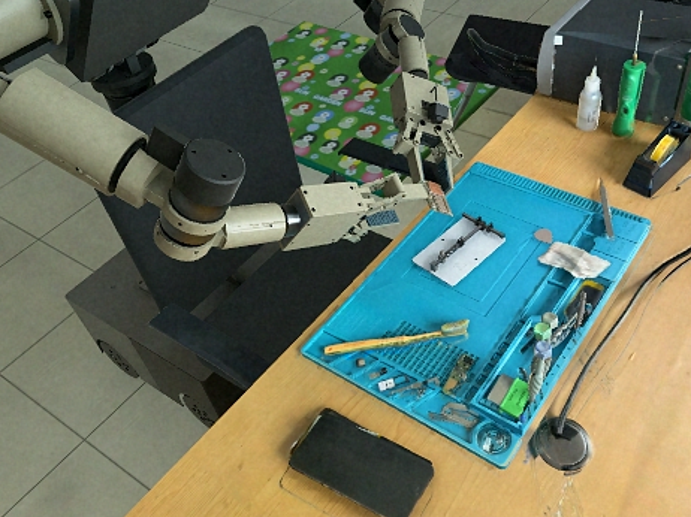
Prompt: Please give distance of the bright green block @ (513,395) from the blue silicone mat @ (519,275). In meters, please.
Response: 0.203 m

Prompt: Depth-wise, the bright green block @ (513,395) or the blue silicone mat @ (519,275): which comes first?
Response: the bright green block

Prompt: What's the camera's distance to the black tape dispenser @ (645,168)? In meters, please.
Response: 0.968 m

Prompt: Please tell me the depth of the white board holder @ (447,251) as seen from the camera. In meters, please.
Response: 0.943 m

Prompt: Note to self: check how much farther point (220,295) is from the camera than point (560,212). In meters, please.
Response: 0.647 m

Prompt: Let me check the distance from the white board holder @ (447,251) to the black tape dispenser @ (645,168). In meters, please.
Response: 0.331 m

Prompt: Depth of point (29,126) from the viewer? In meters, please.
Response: 0.613 m

